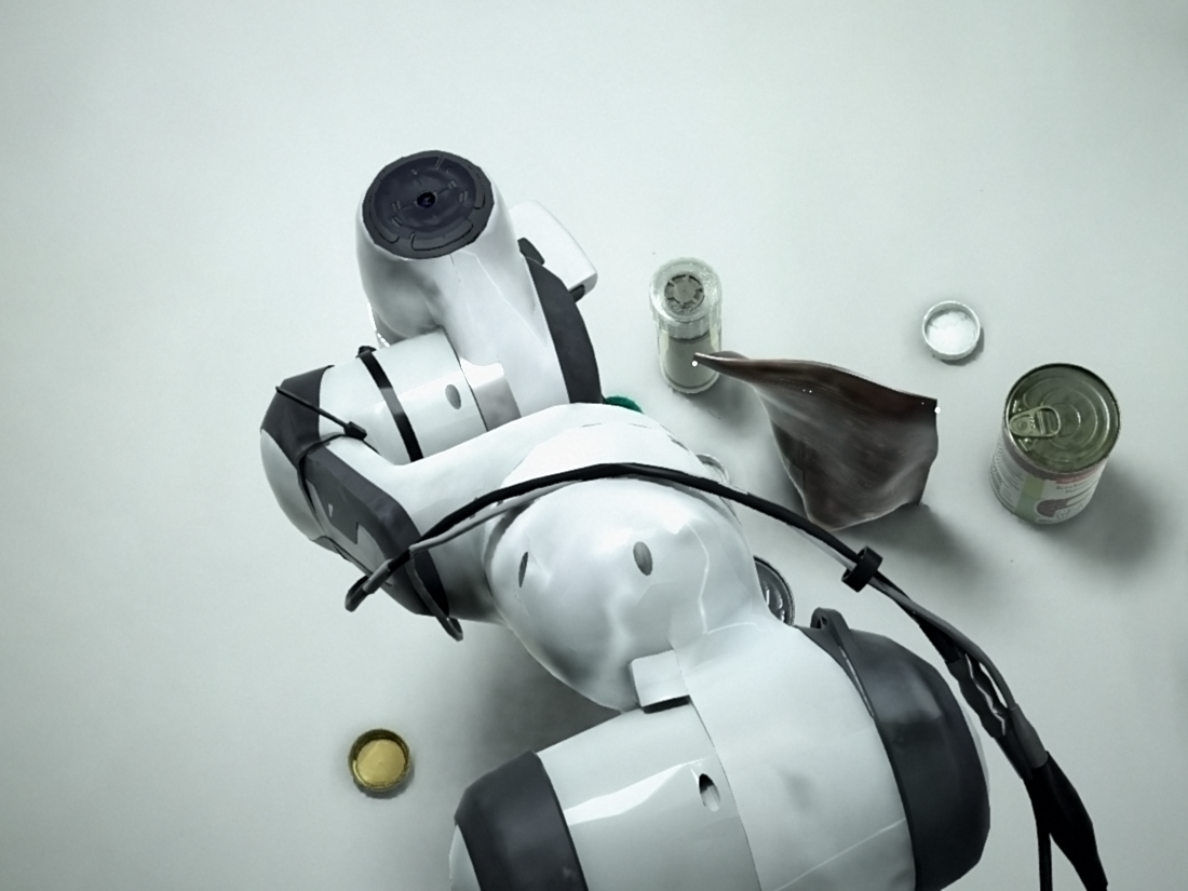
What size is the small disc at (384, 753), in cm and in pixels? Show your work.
Physical span ~ 4.0 cm
Edge pixels: (357, 781), (401, 737)
Apparent span = sqrt((401 - 357)**2 + (781 - 737)**2) = 62 px
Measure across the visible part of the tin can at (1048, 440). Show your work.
Physical span ~ 7.5 cm
Edge pixels: (1001, 419), (1104, 466)
Apparent span = sqrt((1104 - 1001)**2 + (466 - 419)**2) = 113 px
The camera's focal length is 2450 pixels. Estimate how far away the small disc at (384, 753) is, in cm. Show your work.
Distance = focal length * physical span / apparent span = 2450 * 4.0 / 62 = 158.1 cm
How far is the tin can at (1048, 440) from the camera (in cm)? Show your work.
Distance = focal length * physical span / apparent span = 2450 * 7.5 / 113 = 162.6 cm
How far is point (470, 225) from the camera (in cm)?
126.5
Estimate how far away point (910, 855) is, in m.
0.947
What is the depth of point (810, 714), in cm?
94.9
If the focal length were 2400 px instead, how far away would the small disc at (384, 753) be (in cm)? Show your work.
Distance = focal length * physical span / apparent span = 2400 * 4.0 / 62 = 154.8 cm
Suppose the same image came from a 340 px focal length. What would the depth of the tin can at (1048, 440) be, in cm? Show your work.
Distance = focal length * physical span / apparent span = 340 * 7.5 / 113 = 22.6 cm
